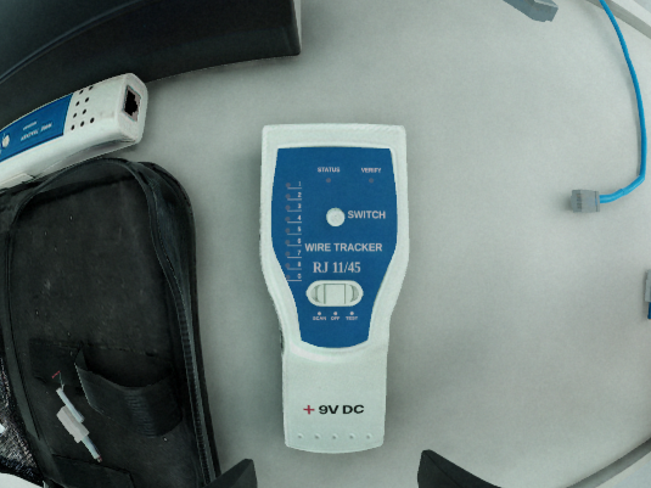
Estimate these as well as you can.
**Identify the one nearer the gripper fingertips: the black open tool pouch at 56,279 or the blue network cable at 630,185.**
the black open tool pouch

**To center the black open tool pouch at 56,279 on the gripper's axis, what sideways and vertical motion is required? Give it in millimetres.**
156 millimeters left, 55 millimeters up

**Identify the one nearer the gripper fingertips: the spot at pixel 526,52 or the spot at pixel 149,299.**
the spot at pixel 149,299

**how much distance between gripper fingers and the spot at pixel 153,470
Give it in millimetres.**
123 millimeters

